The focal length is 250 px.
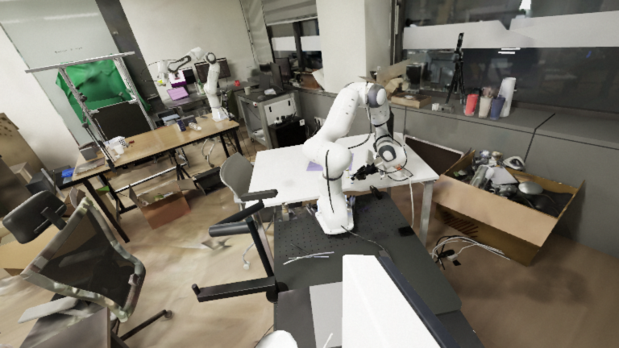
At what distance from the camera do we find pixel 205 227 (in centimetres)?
263.1

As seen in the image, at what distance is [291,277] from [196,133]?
2.173 metres

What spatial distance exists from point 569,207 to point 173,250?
10.655 ft

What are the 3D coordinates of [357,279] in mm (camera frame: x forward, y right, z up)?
(284, 54, -119)

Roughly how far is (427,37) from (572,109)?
137.7 cm

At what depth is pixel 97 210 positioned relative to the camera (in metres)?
1.443

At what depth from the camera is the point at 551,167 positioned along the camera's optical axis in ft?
6.004

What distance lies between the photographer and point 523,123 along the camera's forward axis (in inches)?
75.25

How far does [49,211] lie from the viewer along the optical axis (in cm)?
114.7

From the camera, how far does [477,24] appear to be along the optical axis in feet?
7.289

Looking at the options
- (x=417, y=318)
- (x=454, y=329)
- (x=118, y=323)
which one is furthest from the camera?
(x=118, y=323)

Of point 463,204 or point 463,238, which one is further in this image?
point 463,238

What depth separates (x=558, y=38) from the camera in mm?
1861

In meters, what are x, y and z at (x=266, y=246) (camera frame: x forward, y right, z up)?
(1.783, -0.302, -0.506)

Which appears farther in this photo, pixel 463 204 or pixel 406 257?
pixel 463 204

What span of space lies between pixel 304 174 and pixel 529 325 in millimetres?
1607

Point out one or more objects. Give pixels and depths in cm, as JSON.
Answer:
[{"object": "big carton", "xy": [475, 200], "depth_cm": 171.5}, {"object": "tripod", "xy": [457, 75], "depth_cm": 224.1}, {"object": "shallow box", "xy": [421, 100], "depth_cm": 246.9}, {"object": "white cylinder", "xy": [508, 87], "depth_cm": 195.6}, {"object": "office chair", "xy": [101, 278], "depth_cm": 131.9}, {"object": "beige cup", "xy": [483, 105], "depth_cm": 204.2}]

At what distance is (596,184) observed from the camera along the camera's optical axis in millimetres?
1672
